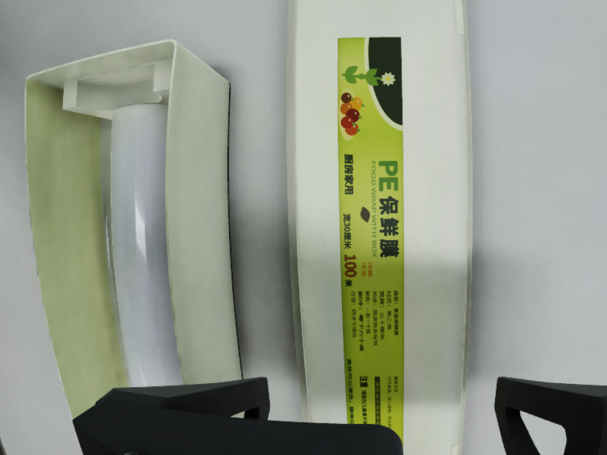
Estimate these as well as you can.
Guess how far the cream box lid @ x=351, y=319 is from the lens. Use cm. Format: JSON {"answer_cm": 18.6}
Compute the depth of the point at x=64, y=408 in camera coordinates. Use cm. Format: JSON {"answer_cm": 25.8}
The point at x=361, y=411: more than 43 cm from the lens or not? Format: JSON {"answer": false}
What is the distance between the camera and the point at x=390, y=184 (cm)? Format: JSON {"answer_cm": 17.7}
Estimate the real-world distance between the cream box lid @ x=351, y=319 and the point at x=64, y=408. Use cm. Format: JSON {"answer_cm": 23.4}
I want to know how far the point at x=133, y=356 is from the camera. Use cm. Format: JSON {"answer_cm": 19.2}
